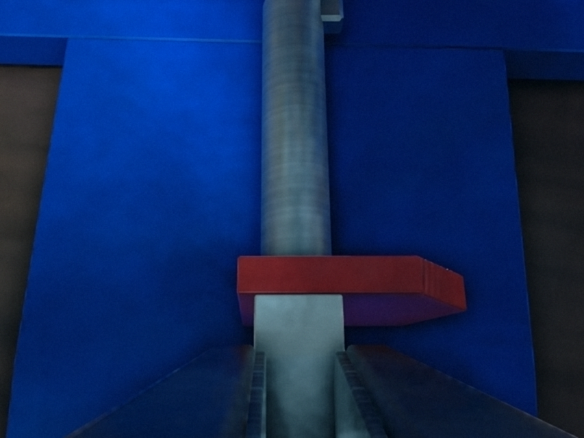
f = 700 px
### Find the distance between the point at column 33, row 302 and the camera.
93 millimeters

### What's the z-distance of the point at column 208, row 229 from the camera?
98 millimeters

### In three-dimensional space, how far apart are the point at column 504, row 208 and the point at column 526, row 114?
25 millimeters

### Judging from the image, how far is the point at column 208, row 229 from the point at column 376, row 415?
52 millimeters

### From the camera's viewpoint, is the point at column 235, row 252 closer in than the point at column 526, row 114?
Yes

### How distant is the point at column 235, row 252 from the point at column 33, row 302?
28 millimeters

